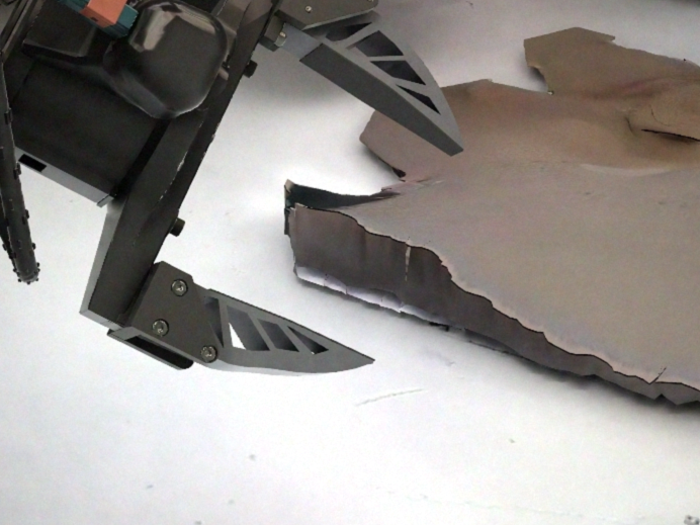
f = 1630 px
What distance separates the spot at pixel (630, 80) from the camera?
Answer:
About 39.3 inches.
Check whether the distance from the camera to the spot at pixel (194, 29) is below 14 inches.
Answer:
No.
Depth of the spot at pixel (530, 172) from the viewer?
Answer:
About 35.4 inches.
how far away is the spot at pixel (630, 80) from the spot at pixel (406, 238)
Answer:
About 9.7 inches.
